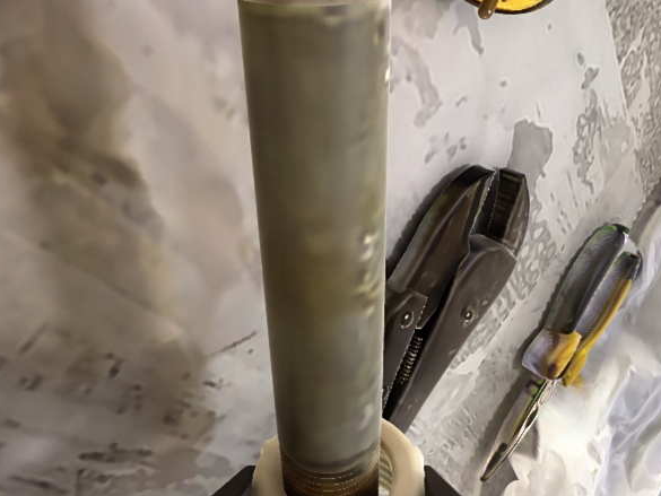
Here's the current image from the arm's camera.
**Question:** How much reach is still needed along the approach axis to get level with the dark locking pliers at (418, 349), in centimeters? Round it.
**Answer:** About 9 centimeters.

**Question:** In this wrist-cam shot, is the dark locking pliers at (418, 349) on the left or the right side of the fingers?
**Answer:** Right.

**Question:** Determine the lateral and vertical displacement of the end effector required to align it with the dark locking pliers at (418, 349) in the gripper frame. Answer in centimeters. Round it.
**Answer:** Right: 3 centimeters / down: 1 centimeter.

